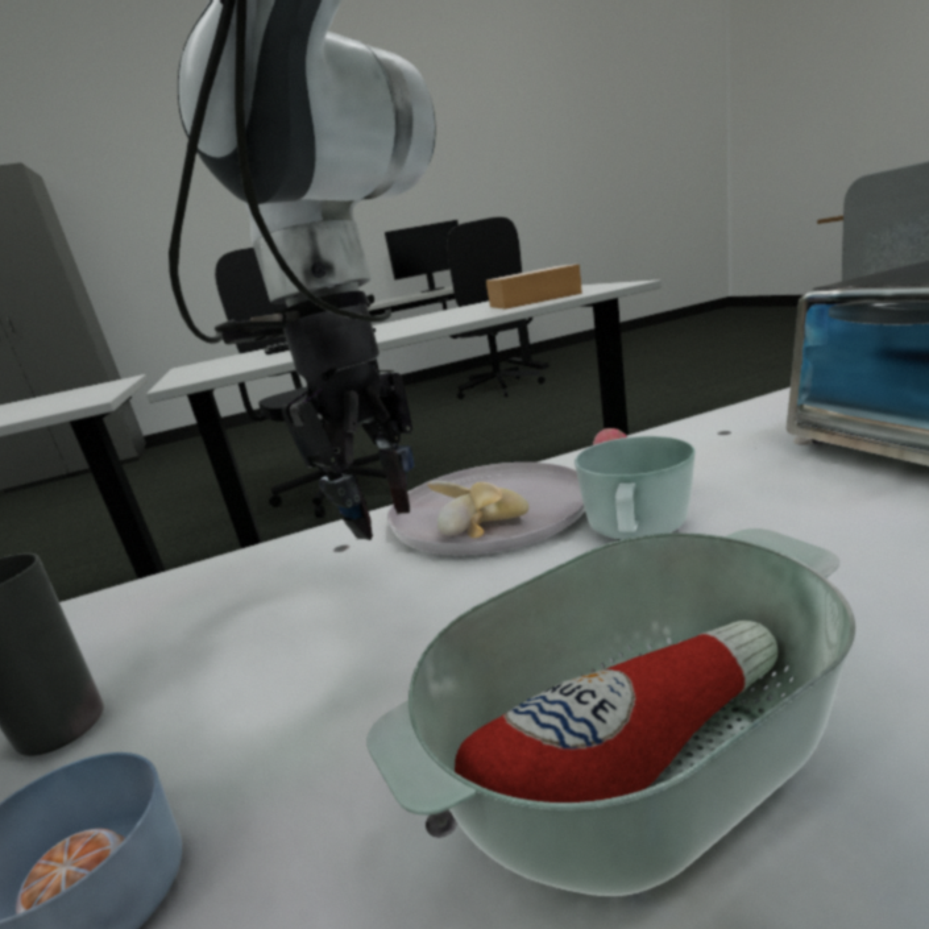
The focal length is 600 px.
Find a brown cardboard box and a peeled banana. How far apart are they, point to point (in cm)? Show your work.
Brown cardboard box: pixel (544, 283), depth ≈ 188.0 cm
Peeled banana: pixel (480, 504), depth ≈ 70.8 cm
Difference in the image plane ≈ 73.8 cm
Depth difference = 188.0 - 70.8 = 117.2 cm
Straight-line distance = sqrt(difference in the image plane^2 + depth difference^2) = sqrt(73.8^2 + 117.2^2) = 138.5 cm
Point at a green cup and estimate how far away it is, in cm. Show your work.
Location: (609, 484)
Edge pixels: (581, 493), (692, 479)
Apparent size = sqrt((692 - 581)^2 + (493 - 479)^2) = 112 px
Real size ≈ 11.6 cm
Distance = focal length * real size / apparent size = 600 * 11.6 / 112 = 62.1 cm
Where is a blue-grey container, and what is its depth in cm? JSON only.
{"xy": [128, 788], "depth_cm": 38.8}
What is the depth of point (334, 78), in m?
0.36
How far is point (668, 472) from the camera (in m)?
0.60
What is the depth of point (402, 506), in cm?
59.6
